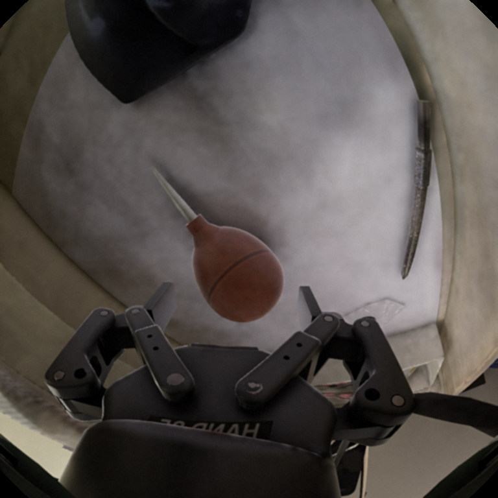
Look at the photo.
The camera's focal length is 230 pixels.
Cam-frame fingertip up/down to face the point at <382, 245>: up
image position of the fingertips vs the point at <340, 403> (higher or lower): higher
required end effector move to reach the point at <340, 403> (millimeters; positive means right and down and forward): 185, 316, 98
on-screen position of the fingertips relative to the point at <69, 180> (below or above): below
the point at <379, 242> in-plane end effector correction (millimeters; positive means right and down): 111, -33
